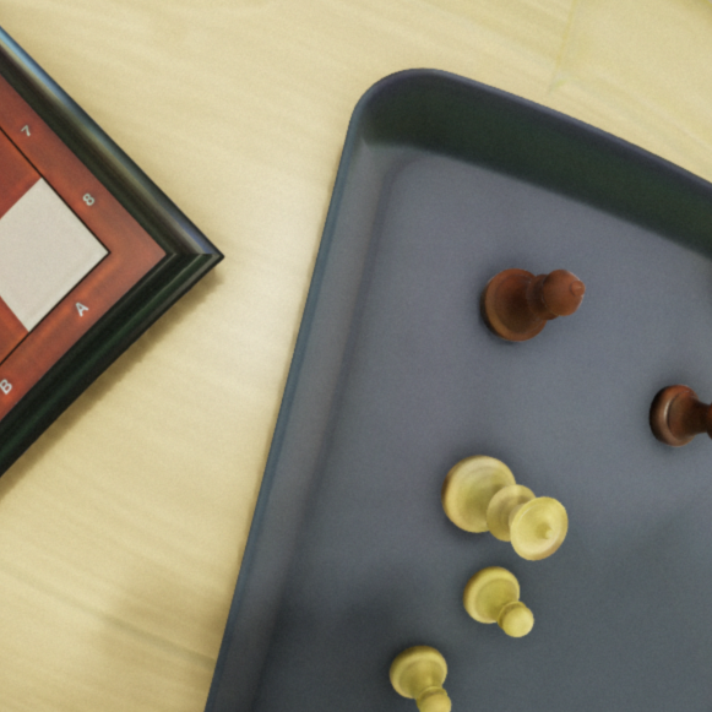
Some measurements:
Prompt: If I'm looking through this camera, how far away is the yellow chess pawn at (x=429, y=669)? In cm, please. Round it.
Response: 18

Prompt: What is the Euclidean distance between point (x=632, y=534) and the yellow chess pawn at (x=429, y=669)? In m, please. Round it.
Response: 0.10

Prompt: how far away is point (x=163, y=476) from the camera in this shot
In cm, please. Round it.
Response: 18

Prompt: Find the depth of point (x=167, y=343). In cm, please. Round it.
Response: 18

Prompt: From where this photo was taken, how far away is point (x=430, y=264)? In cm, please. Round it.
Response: 19

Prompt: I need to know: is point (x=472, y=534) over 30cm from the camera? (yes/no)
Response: No.

